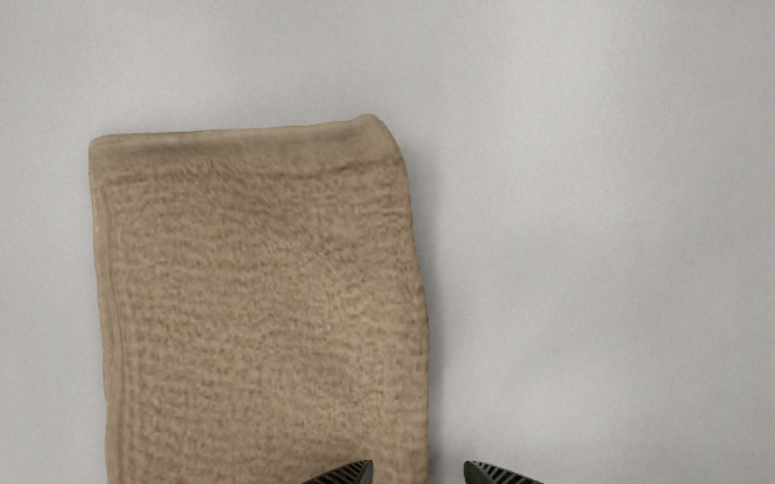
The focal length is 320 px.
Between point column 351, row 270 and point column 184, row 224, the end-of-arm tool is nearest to point column 351, row 270.
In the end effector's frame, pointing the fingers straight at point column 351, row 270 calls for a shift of 2.9 cm to the left and 7.8 cm up.
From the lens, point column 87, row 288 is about 17.3 cm away.
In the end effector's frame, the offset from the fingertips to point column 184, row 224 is 10.9 cm to the left, 9.8 cm up and 1.9 cm forward.
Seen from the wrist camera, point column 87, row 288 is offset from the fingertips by 17.3 cm to the left.
